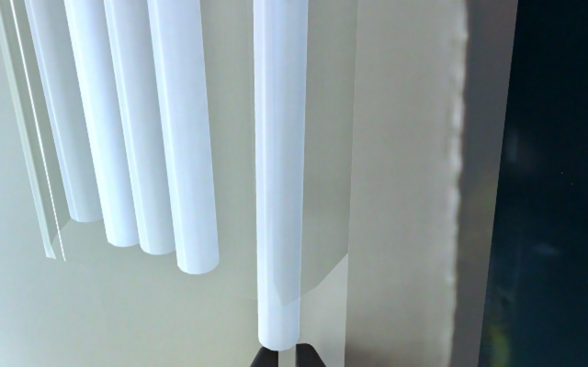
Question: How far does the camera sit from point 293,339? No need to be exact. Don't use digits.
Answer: eleven centimetres

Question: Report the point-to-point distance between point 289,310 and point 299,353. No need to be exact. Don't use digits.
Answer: one centimetre

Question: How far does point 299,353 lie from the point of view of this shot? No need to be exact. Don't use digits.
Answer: ten centimetres

